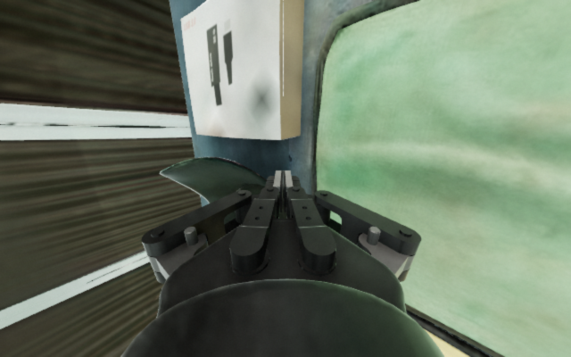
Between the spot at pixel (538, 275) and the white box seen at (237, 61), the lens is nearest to the spot at pixel (538, 275).
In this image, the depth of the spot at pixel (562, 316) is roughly 0.12 m.
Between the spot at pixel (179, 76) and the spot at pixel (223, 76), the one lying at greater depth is the spot at pixel (179, 76).
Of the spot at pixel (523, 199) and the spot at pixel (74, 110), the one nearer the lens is the spot at pixel (523, 199).
